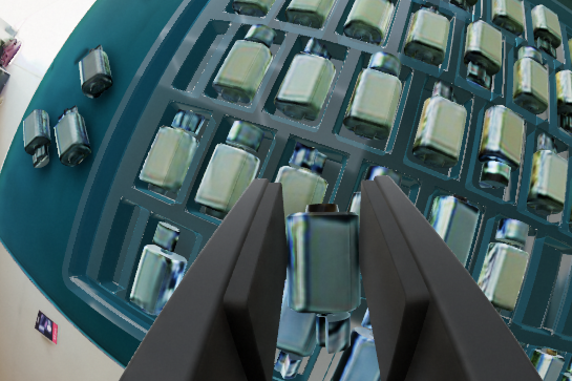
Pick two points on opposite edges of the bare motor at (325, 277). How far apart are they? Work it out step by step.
True size ≈ 1.9 cm
Endpoints: (286, 279), (359, 277)
Size in pixels = √((359 - 286)² + (279 - 277)²) = 73 px
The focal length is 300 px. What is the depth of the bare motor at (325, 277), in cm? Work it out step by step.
Distance from the camera = focal length × true size / size in pixels = 300 × 1.9 / 73 = 7.8 cm
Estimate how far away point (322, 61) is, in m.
0.115
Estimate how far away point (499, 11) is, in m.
0.119
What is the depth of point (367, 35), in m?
0.121
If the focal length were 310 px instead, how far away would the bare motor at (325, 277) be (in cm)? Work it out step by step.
Distance from the camera = focal length × true size / size in pixels = 310 × 1.9 / 73 = 8.1 cm
